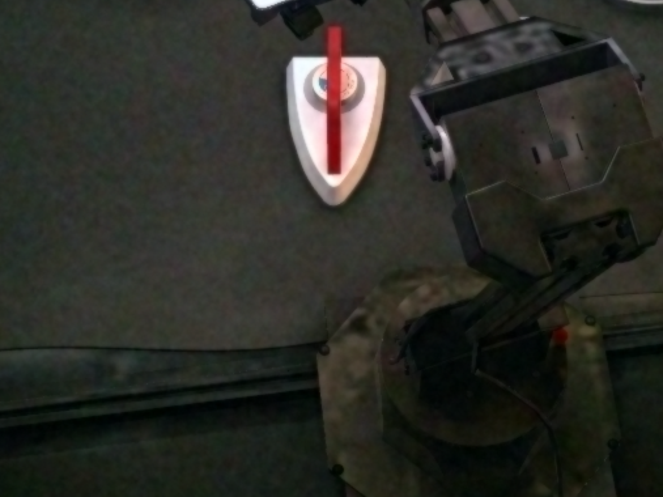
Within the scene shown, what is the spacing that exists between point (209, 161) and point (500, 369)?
32.5 cm

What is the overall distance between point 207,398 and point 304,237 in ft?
0.504

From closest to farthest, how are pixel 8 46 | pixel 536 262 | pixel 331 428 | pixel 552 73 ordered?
pixel 536 262 → pixel 552 73 → pixel 331 428 → pixel 8 46

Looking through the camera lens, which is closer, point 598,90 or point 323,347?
point 598,90

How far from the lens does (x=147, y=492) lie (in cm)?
116.2

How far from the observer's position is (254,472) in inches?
45.94

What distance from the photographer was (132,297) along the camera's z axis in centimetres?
122.7

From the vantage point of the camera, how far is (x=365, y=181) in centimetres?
126.6

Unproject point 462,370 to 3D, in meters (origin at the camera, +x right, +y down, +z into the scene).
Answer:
(0.084, 0.078, 1.049)

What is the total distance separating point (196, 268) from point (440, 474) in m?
0.257

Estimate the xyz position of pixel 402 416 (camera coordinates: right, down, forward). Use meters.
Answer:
(0.046, 0.110, 1.076)

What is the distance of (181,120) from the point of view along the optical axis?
1.292 metres

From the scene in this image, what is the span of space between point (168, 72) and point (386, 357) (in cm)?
35.3

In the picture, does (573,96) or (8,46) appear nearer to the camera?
(573,96)

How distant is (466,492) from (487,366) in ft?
0.283

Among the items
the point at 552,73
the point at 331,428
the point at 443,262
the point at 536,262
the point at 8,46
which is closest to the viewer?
the point at 536,262

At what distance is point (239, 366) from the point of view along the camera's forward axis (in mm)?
1202

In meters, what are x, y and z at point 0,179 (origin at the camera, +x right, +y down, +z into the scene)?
(-0.256, -0.053, 1.272)

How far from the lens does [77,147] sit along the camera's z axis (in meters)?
1.283

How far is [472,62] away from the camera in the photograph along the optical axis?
776 millimetres

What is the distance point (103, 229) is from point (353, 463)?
277 millimetres

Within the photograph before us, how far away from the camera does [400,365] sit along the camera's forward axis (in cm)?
108.3
